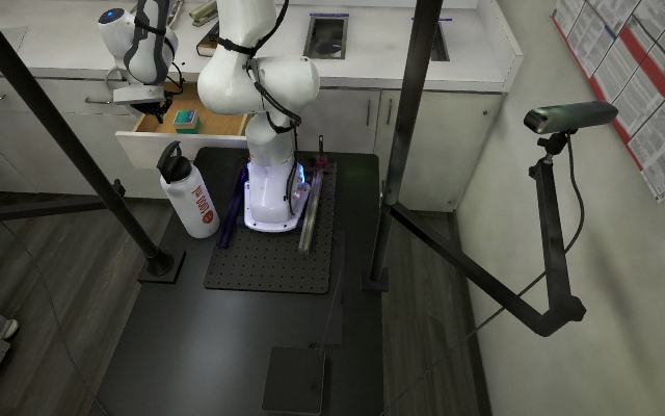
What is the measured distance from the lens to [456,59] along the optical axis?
4.561 feet

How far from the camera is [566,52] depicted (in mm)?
976

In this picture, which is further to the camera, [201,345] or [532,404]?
[532,404]

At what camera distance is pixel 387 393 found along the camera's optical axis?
57.83 inches

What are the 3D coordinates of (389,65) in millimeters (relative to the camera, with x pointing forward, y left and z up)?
(1370, -213, 537)

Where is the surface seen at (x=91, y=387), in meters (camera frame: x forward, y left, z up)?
(1.487, 0.982, -0.731)

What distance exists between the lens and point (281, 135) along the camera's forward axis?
0.836m

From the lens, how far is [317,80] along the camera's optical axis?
2.526 ft

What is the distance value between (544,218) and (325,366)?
0.518 meters

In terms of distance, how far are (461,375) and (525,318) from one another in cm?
113.1

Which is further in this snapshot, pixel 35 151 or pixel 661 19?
pixel 35 151

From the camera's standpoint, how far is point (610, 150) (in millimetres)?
794

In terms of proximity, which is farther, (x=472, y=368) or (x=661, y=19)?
(x=472, y=368)

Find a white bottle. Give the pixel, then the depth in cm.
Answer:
(200, 226), 93.8 cm

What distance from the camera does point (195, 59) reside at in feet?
4.584

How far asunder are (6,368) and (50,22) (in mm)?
1492

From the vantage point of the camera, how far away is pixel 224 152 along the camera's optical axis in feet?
3.901

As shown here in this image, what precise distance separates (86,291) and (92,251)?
234mm
